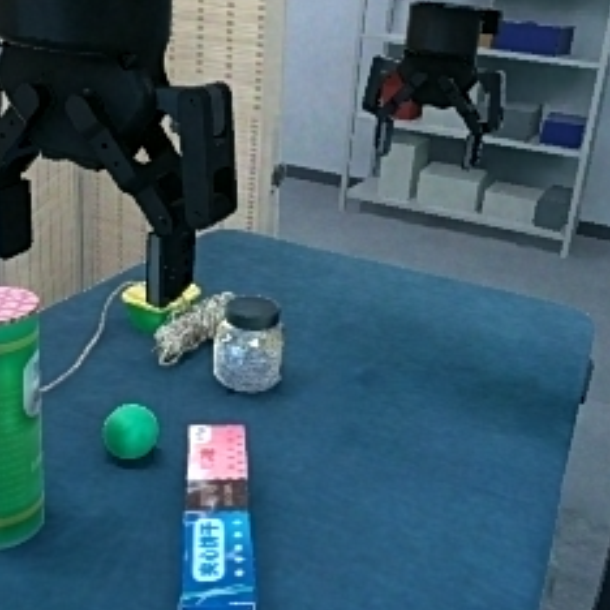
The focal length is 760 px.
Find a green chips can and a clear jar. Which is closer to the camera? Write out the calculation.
Green chips can: pixel (11, 358), depth ≈ 57.1 cm
Clear jar: pixel (246, 366), depth ≈ 85.4 cm
Compare the depths: 57.1 < 85.4
Closer to the camera: green chips can
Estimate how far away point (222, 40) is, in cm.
139.2
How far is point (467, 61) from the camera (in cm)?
75.9
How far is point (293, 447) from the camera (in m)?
0.792
